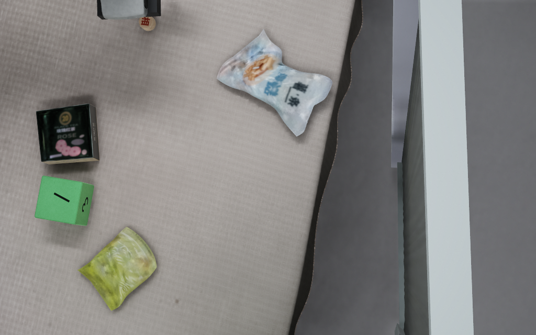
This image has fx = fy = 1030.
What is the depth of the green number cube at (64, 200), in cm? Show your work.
True span ≈ 9.0 cm
Opposite edges: (38, 196), (90, 205)
Span in the image = sqrt((90 - 38)^2 + (205 - 196)^2) = 53 px
Distance from the camera = focal length * true span / span in the image = 1030 * 9.0 / 53 = 174.9 cm
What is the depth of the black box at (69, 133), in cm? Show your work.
True span ≈ 9.6 cm
Opposite edges: (38, 136), (97, 131)
Span in the image = sqrt((97 - 38)^2 + (136 - 131)^2) = 59 px
Distance from the camera = focal length * true span / span in the image = 1030 * 9.6 / 59 = 167.6 cm
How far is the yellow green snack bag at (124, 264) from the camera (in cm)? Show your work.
True span ≈ 11.1 cm
Opposite edges: (96, 289), (147, 244)
Span in the image = sqrt((147 - 96)^2 + (289 - 244)^2) = 68 px
Distance from the camera = focal length * true span / span in the image = 1030 * 11.1 / 68 = 168.1 cm
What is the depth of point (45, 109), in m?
1.689
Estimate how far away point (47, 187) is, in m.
1.643
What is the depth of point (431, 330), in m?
0.591
